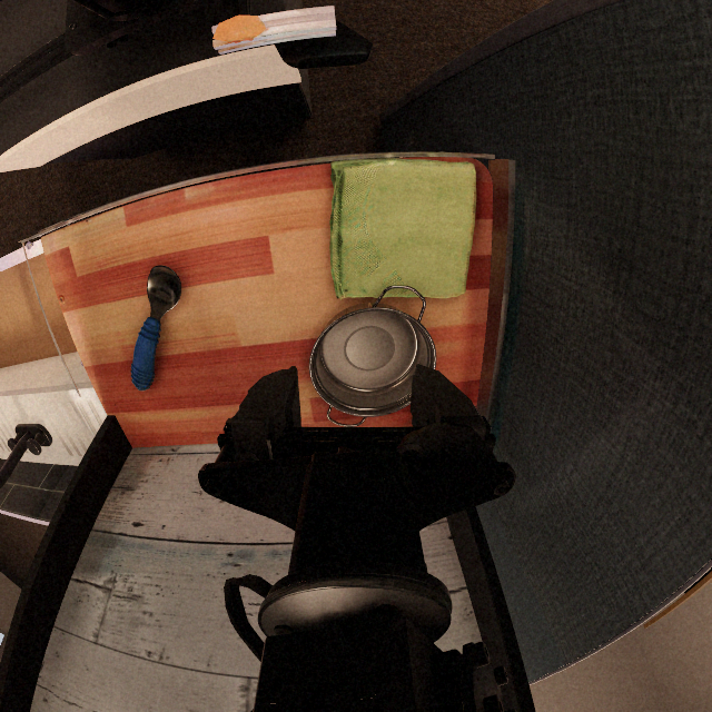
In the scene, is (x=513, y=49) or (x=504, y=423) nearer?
(x=513, y=49)

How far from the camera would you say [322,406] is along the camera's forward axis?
1.060 ft

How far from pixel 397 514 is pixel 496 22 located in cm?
95.7

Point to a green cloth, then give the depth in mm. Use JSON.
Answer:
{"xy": [391, 241], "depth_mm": 241}

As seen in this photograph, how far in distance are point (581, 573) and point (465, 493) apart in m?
0.23

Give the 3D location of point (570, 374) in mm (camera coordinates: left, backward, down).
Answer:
(-159, -228, 14)

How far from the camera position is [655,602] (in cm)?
12.3

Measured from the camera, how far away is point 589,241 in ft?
0.60

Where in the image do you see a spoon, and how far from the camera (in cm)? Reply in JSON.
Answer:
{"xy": [144, 373], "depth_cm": 27.8}

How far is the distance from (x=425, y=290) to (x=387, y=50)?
66.0 centimetres

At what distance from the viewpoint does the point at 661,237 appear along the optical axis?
0.12 meters

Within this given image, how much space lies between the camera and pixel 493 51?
0.20 meters

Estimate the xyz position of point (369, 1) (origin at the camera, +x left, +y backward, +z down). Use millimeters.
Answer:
(-30, -481, -758)

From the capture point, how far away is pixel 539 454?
0.28m

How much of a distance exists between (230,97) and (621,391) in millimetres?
475

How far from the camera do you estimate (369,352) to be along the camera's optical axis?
0.30 meters

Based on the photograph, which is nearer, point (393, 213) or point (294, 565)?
point (294, 565)

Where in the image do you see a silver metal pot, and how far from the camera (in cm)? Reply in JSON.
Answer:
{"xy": [346, 359], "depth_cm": 29.9}

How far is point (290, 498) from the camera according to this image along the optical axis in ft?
0.33

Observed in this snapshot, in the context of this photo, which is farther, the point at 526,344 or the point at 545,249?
the point at 526,344
